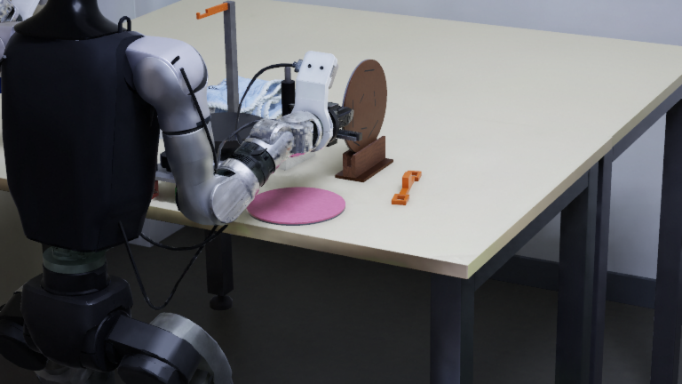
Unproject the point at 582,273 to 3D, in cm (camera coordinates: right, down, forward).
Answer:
(40.4, 13.6, 260.9)

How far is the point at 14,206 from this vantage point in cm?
374.3

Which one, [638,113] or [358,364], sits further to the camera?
[358,364]

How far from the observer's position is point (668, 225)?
10.364ft

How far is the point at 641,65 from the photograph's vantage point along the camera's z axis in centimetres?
296.8

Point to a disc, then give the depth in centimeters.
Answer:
(302, 203), 229.5 centimeters

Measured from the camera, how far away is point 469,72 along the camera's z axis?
294.2cm

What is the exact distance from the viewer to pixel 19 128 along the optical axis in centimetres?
205.8

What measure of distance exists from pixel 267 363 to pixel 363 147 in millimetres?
1211

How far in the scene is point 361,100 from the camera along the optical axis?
2.385 meters

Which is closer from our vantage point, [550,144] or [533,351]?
[550,144]

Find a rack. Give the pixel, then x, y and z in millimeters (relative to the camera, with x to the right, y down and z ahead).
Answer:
[368, 156], at (42, -55, 2419)

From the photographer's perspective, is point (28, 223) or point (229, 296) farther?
point (229, 296)

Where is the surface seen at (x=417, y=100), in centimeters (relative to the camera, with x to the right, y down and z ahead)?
(13.7, -16.2, 277.8)

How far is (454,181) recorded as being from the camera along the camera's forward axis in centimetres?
238.4

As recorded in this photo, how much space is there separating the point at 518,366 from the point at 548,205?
120.8 centimetres

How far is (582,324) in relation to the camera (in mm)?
2641

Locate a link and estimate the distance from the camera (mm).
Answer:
(409, 177), 2345 mm

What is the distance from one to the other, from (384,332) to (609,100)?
3.576 ft

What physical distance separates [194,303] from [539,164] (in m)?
1.564
